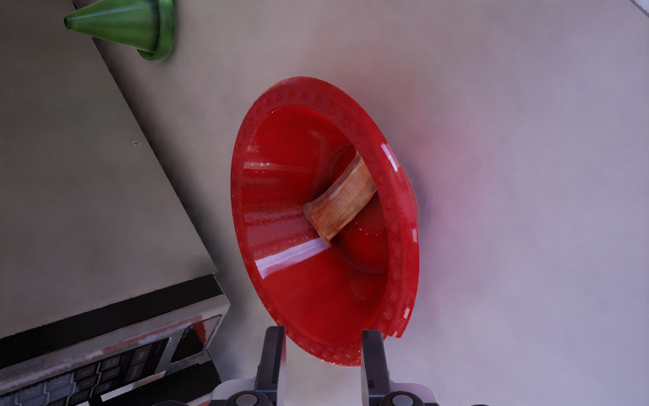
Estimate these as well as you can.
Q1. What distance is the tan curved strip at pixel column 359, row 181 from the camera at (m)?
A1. Roughly 0.320 m.

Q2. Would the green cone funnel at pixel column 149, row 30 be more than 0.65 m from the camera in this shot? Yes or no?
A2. No

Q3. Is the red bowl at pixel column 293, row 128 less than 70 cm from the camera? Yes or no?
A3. Yes

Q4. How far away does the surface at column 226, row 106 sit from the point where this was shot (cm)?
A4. Looks like 43.7 cm.

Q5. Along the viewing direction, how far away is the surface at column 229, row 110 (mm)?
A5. I'd say 435 mm.

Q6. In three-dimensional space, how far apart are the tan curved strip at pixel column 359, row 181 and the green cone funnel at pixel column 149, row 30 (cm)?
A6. ~25.5 cm

